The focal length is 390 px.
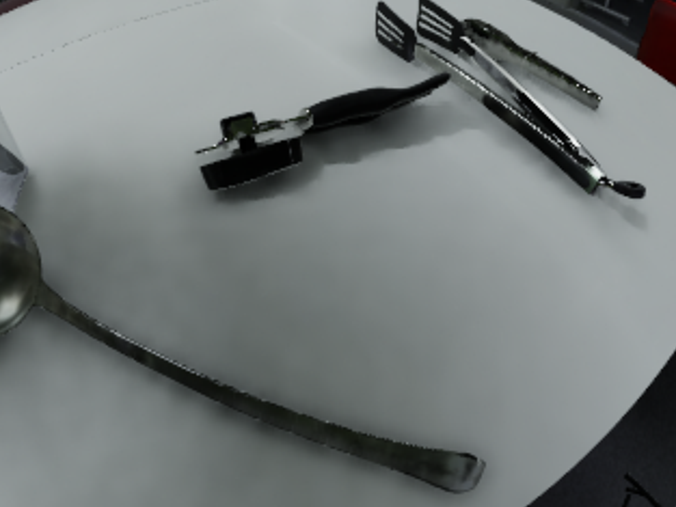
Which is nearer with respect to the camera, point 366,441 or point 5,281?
point 366,441

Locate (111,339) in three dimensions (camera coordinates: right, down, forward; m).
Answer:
(-0.118, 0.050, 0.182)

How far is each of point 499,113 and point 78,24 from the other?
74.5 cm

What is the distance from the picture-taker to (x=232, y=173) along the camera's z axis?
247mm

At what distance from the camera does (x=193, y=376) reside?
176mm

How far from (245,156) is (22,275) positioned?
0.174 metres

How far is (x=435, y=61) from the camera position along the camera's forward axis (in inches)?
13.59

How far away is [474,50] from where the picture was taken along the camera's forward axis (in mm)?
368

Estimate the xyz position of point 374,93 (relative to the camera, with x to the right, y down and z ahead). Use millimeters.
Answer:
(29, -114, 268)

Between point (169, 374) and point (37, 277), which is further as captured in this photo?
point (37, 277)

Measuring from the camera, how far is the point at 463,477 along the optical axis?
0.153 meters

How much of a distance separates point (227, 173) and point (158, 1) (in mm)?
598

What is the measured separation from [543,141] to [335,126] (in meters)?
0.173

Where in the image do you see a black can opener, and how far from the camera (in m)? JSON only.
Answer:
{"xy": [331, 117], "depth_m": 0.262}

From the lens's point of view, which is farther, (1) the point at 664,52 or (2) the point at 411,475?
(1) the point at 664,52

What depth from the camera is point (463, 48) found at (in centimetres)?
38.4

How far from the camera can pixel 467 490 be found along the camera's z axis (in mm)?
154

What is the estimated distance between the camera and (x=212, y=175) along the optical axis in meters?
0.246
